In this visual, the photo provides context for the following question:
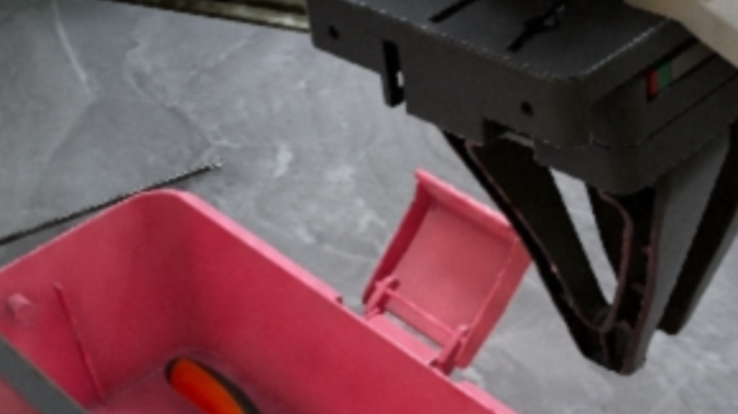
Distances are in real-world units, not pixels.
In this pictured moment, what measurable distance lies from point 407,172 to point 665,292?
37.8 cm

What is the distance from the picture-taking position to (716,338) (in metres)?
0.572

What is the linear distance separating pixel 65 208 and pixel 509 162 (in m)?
0.418

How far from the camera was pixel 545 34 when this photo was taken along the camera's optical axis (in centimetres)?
25.7

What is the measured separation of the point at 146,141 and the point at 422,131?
12.7 centimetres

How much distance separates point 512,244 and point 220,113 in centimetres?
28.9

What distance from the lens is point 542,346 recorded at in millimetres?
584

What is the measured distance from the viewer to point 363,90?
74.5 centimetres

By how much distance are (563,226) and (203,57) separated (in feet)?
1.590

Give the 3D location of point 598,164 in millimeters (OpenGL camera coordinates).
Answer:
(38, 7, -263)

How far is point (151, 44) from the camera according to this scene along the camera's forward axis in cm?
81.1

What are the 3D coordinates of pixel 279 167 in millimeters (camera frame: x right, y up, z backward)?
(-38, 17, -706)

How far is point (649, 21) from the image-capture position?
10.08 inches

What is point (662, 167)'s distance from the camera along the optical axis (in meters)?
0.267

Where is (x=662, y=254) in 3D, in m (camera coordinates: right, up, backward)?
(0.054, -0.009, -0.295)

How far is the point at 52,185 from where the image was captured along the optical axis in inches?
28.50

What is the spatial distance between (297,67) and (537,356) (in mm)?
244

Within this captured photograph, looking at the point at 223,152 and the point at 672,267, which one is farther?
the point at 223,152

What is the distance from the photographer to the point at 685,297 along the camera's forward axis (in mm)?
335
